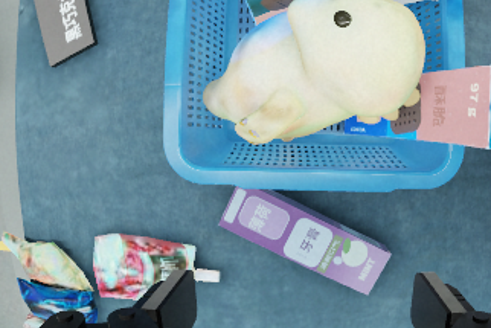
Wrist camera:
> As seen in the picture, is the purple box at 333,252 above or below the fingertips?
above
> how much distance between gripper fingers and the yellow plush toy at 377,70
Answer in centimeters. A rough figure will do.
16
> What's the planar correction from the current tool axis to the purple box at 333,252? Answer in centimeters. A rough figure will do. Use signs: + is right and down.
3, 7
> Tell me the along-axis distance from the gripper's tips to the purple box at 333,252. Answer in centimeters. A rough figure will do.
25
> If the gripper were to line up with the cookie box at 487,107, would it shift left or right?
right
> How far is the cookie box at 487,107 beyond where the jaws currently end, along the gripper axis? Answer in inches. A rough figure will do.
3
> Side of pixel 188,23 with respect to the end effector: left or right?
left
